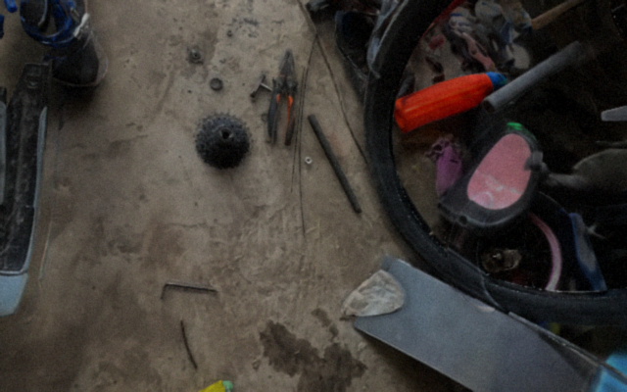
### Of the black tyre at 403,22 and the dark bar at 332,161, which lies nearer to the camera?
The black tyre

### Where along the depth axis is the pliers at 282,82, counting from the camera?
897 mm

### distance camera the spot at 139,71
834 mm

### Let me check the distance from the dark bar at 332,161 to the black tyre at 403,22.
298 mm

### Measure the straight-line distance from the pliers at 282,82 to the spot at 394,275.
458 mm

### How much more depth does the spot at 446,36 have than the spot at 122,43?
205 mm

